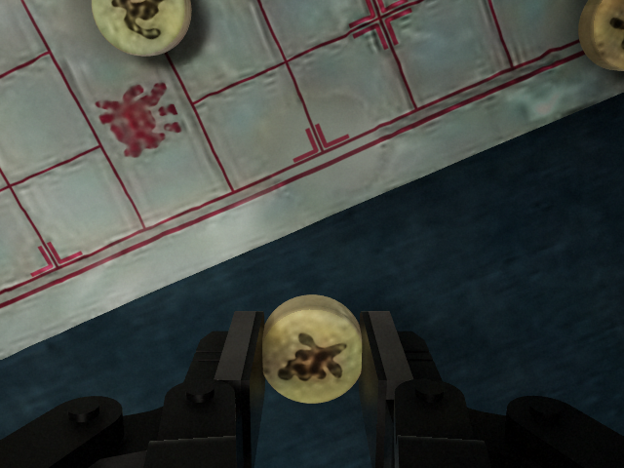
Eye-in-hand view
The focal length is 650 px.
depth to point (x=481, y=137)	193 mm.
point (x=190, y=189) camera depth	195 mm.
dist point (x=319, y=334) to point (x=170, y=150)	77 mm.
